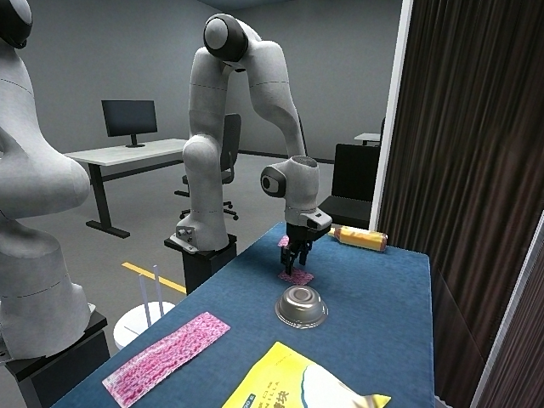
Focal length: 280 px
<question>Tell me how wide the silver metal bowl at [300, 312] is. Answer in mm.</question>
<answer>about 114mm</answer>
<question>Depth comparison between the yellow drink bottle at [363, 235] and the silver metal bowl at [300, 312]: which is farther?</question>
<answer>the yellow drink bottle</answer>
